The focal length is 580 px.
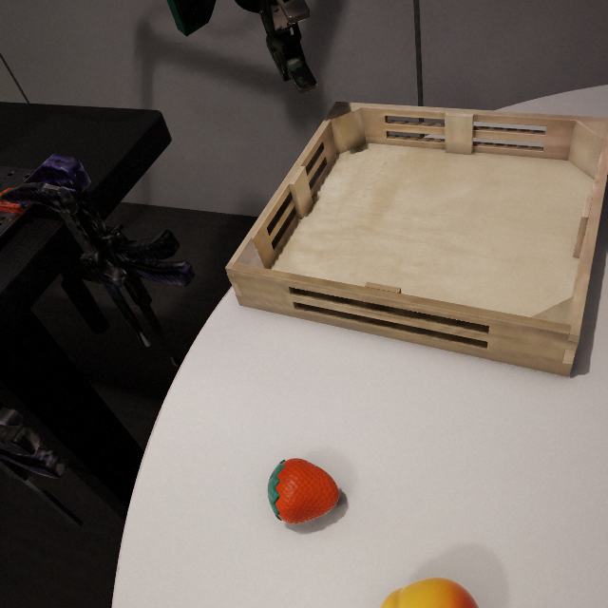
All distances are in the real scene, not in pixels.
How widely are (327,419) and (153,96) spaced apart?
137.8 cm

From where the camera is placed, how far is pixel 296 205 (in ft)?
2.036

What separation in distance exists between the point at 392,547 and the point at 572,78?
3.618ft

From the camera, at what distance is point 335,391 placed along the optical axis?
48.7 cm

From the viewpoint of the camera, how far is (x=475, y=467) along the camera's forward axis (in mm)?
423

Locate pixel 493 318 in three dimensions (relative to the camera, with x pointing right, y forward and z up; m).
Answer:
(0.143, 0.440, -0.011)

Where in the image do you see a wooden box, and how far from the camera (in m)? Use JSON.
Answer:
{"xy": [506, 222], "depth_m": 0.573}

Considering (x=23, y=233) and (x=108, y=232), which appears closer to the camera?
(x=23, y=233)

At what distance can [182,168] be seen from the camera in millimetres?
1778

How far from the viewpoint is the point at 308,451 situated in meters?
0.456

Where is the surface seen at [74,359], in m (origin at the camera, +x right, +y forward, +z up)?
(-0.624, 1.586, -0.151)

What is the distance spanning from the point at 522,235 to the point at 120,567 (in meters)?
0.449

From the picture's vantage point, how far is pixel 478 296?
0.519m

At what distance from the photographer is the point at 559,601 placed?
0.358 metres

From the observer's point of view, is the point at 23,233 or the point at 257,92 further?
the point at 257,92

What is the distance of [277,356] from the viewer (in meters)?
0.523

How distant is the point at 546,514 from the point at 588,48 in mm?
1038

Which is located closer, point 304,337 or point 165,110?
point 304,337
